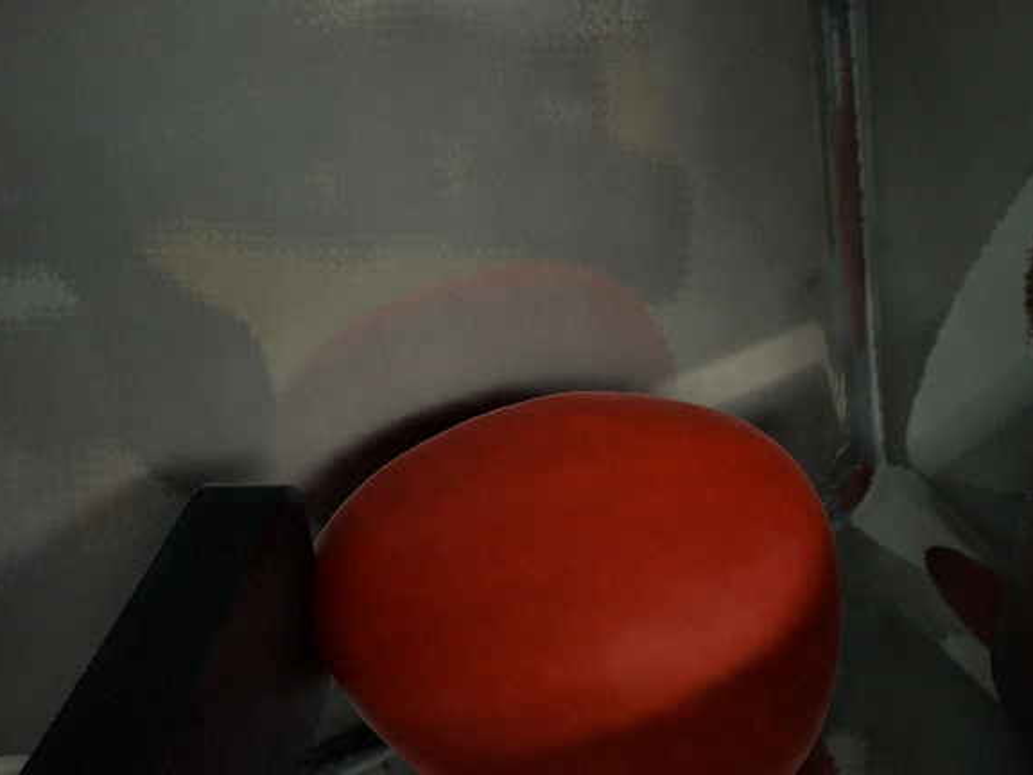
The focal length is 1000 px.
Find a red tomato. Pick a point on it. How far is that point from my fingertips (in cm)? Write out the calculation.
Where the fingertips would meet: at (661, 513), depth ≈ 9.0 cm
Red tomato: at (433, 580), depth ≈ 7.9 cm
Forward = object depth - fingertip depth = 7.9 - 9.0 = -1.1 cm
Right of the fingertips ≈ -1.9 cm
Down from the fingertips ≈ 0.4 cm
Straight-line distance = √(forward² + right² + down²) = √((-1.1)² + (-1.9)² + 0.4²) = 2.2 cm
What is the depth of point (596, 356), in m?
0.101
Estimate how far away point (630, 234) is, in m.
0.096
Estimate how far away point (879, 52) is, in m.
0.090
